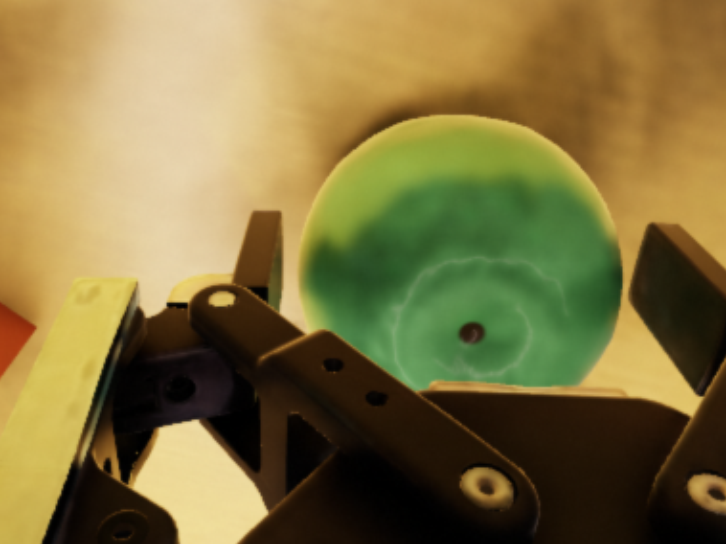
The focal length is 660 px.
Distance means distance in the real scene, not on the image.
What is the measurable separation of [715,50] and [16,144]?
0.196 m

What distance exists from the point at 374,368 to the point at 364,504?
0.062 feet

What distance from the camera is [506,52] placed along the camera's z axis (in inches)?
7.06

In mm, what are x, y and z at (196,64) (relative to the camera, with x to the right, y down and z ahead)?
(-46, -57, 177)

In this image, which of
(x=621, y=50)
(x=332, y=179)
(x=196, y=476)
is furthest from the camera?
(x=196, y=476)

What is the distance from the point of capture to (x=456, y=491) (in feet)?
0.251

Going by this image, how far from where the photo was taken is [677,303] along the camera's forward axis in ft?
0.478

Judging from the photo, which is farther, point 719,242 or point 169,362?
point 719,242

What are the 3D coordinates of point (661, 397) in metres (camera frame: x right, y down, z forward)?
(0.103, 0.043, 0.238)

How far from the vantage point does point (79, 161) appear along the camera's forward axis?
0.619 ft

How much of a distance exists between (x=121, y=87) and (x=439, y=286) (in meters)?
0.108

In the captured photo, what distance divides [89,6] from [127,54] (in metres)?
0.015

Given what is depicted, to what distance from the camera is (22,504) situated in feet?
0.234

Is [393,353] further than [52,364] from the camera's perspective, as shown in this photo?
Yes

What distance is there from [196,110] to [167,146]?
14mm

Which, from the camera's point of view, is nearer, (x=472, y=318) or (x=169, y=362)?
(x=169, y=362)

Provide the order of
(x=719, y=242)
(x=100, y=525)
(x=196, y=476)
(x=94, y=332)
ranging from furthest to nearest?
1. (x=196, y=476)
2. (x=719, y=242)
3. (x=94, y=332)
4. (x=100, y=525)

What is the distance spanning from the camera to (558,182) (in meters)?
0.140

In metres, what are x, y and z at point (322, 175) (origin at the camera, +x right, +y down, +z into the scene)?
(-0.012, -0.029, 0.194)

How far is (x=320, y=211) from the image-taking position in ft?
0.501

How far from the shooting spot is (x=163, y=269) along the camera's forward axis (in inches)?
8.14

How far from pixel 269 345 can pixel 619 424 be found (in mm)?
52

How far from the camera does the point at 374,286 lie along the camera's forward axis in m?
0.137
